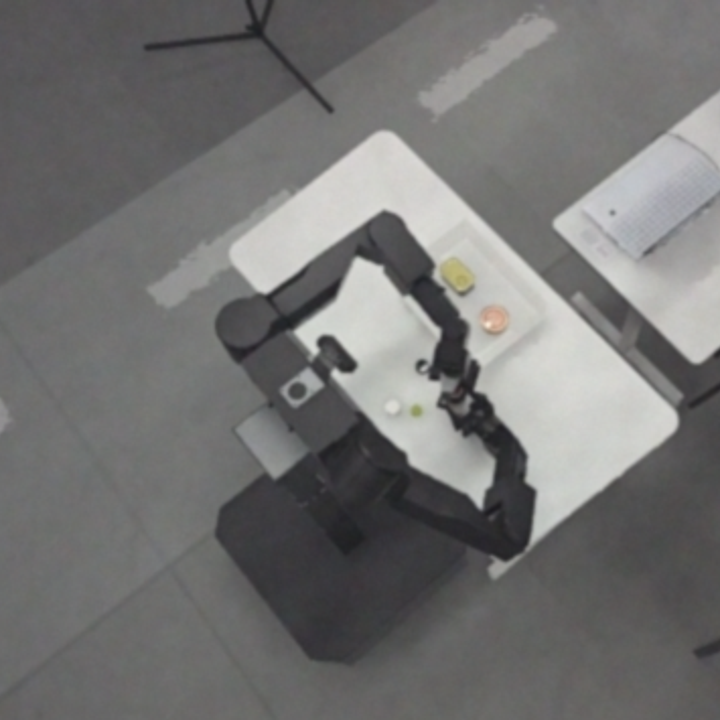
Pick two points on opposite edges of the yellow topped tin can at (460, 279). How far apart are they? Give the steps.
Real size ≈ 10.8 cm
Edges: (444, 263), (472, 291)
Size in the image = sqrt((472 - 444)^2 + (291 - 263)^2) = 40 px
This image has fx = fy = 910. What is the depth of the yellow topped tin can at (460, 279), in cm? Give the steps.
Depth = focal length * real size / size in the image = 910 * 10.8 / 40 = 245.7 cm
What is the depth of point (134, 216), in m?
3.453
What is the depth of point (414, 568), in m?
2.731
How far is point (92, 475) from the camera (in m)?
3.100
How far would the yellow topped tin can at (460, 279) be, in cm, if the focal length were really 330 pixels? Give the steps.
Depth = focal length * real size / size in the image = 330 * 10.8 / 40 = 89.1 cm
